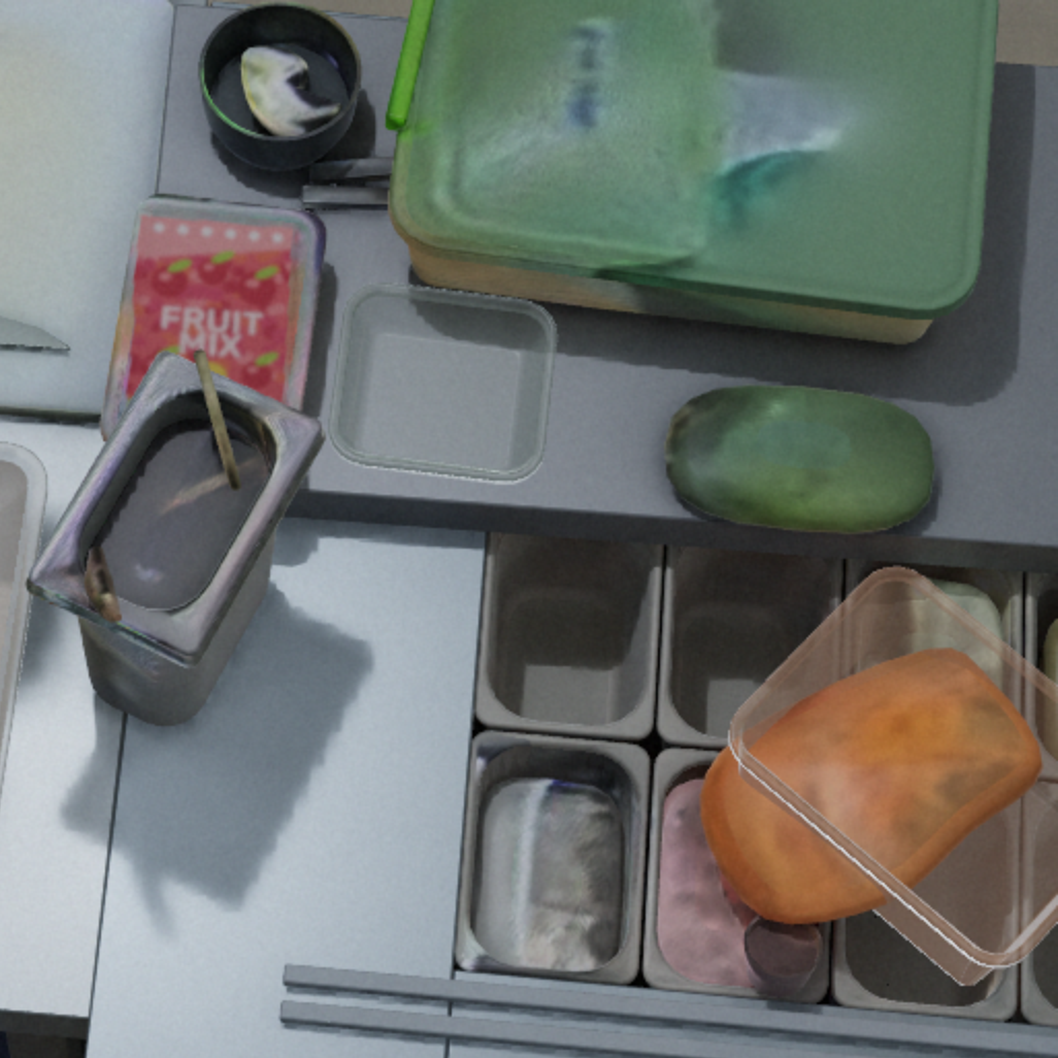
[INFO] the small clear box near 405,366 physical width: 0.4 feet.
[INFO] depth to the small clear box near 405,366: 7.5 feet.
